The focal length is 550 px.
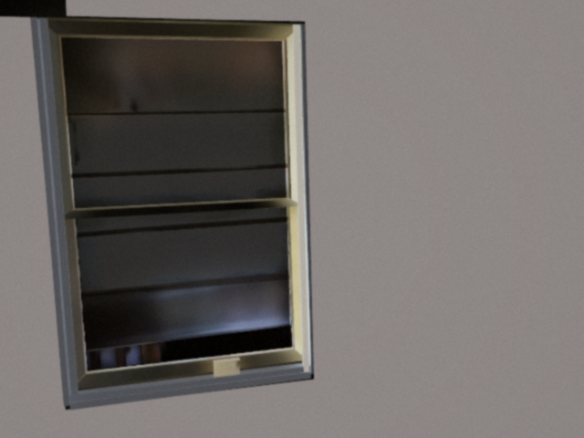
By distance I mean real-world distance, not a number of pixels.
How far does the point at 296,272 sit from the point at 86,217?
825mm

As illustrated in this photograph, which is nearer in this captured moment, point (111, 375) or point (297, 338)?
point (111, 375)

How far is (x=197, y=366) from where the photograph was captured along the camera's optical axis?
2155 mm

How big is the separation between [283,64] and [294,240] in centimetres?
70.3

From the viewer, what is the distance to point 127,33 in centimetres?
191.4

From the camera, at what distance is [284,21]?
2001 millimetres

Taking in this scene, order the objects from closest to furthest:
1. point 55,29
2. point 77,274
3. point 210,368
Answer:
point 55,29 → point 77,274 → point 210,368

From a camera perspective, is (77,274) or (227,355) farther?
(227,355)

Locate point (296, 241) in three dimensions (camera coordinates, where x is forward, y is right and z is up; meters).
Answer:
(2.191, 0.016, -0.090)

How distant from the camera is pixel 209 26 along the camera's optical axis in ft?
6.487

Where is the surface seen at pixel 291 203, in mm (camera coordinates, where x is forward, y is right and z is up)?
(2131, -2, 62)

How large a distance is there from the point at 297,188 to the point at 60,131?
0.876m

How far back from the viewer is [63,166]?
1.918 m

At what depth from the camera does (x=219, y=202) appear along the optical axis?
6.787 ft

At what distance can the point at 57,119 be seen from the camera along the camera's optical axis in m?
1.895

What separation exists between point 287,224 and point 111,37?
3.089ft

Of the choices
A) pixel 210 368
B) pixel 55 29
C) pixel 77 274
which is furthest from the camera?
pixel 210 368

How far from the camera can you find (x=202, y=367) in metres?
2.160

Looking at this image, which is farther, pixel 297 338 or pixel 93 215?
pixel 297 338

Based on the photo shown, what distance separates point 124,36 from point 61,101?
12.48 inches

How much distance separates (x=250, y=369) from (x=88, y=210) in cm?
91.7

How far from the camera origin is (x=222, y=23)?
1.969 metres

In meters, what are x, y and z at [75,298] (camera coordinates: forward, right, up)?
(2.013, -0.799, -0.294)
